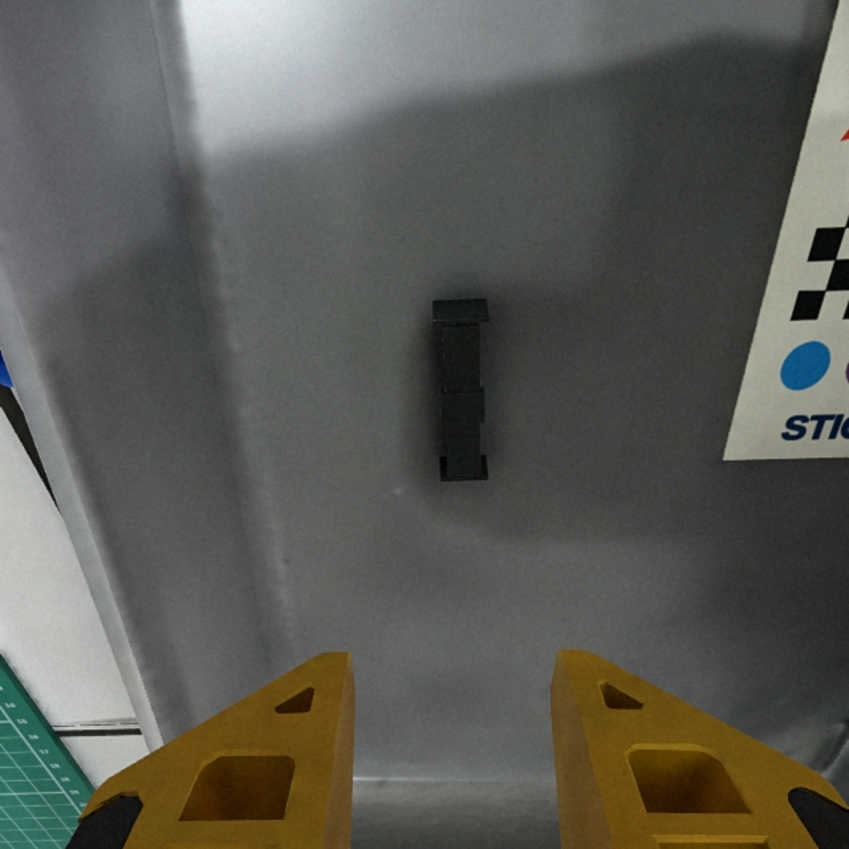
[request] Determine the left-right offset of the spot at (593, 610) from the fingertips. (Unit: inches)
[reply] Close to 1.8 inches right.
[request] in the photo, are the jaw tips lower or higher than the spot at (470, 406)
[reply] The jaw tips are lower in the photo.
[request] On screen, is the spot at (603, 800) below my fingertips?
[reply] Yep.
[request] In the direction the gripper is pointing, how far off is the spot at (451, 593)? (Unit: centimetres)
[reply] Roughly 7.2 centimetres ahead of the tips.
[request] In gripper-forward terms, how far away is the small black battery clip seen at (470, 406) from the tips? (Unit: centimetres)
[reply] I'd say 6.4 centimetres.
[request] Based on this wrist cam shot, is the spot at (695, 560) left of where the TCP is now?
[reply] Nope
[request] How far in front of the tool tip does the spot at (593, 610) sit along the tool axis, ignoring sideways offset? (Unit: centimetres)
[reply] Close to 7.2 centimetres.
